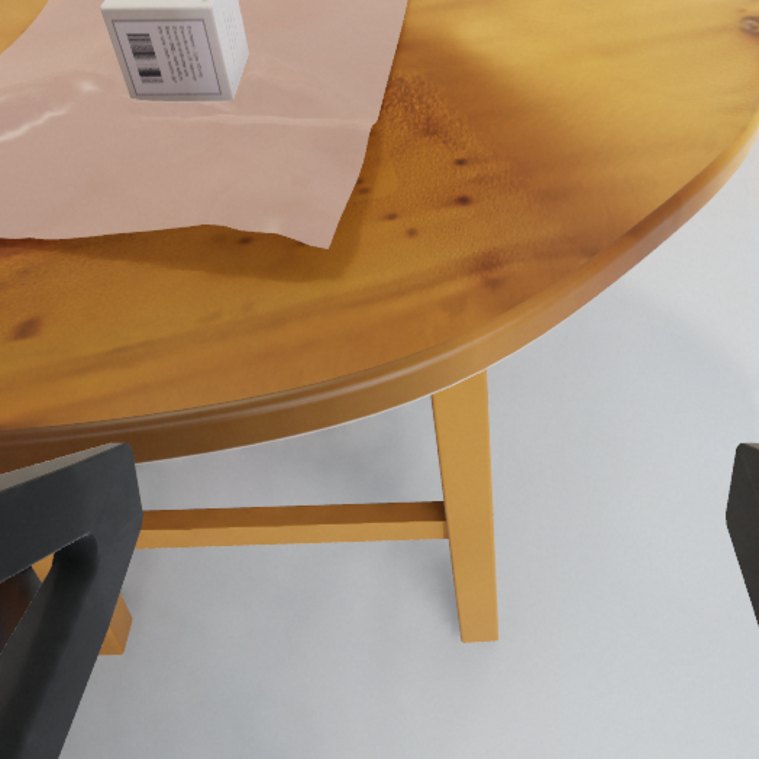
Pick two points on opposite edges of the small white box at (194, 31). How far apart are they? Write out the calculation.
Physical size ≈ 5.9 cm
Endpoints: (107, 31), (244, 31)
Size in pixels = 244 - 107 = 137 px
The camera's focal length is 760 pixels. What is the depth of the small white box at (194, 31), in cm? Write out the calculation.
Depth = focal length * physical size / size in pixels = 760 * 5.9 / 137 = 32.7 cm
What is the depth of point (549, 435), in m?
0.873
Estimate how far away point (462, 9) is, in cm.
39.4
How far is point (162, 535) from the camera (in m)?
0.583
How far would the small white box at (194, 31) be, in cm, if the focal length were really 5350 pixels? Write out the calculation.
Depth = focal length * physical size / size in pixels = 5350 * 5.9 / 137 = 230.4 cm
